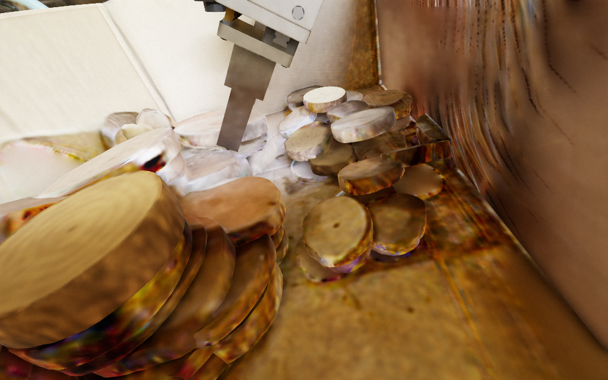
The range from the camera to point (x=556, y=303) is 0.103 m.
Between point (x=498, y=123) and point (x=567, y=189), the one that comes first in depth is point (x=567, y=189).
The scene depth at point (x=338, y=315) is 0.120 m.
The range from the camera to the large branch slice @ (x=140, y=289) is 0.085 m.
Of point (x=479, y=367) and point (x=243, y=233), the lower depth value goes to point (x=479, y=367).
The distance between the lens and point (x=374, y=50) is 0.287 m.
